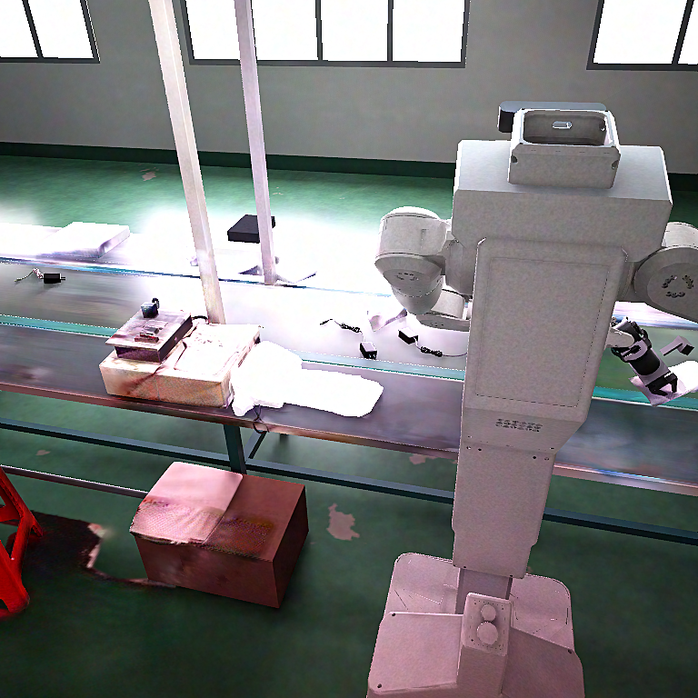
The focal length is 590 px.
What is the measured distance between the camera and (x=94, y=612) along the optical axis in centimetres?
192.8

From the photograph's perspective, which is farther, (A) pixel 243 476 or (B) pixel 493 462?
(A) pixel 243 476

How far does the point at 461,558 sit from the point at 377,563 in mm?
759

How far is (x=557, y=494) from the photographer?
2307 mm

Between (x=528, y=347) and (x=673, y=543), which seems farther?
(x=673, y=543)

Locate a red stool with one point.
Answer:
(5, 561)

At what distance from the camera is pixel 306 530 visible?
7.059 ft

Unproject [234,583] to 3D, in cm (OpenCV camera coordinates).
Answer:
(-36.7, 75.6, 190.9)

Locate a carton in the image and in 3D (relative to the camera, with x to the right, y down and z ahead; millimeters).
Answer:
(276, 518), at (-235, 552, 1932)

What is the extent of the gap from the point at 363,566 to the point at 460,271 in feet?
4.555

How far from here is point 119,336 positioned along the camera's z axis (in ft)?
5.396

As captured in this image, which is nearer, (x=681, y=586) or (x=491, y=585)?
(x=491, y=585)

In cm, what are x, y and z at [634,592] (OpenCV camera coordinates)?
(93.8, 79.8, 194.7)

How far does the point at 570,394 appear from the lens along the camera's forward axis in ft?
2.857

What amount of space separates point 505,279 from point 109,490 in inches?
72.79

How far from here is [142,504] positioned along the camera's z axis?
1977mm

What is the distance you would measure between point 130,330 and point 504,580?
1.182 m

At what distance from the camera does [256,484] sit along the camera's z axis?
2.059m

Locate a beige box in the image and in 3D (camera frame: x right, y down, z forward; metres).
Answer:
[144,385], at (-0.556, 0.100, 1.617)

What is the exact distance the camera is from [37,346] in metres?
1.904
